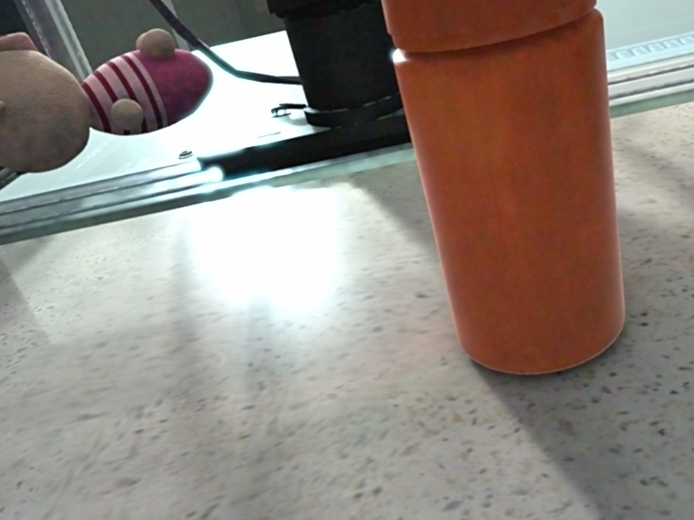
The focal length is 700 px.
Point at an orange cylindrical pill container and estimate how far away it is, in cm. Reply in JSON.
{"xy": [505, 161], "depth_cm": 16.3}
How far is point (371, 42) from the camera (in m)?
0.386
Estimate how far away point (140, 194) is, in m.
0.433
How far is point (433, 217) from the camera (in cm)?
19.0
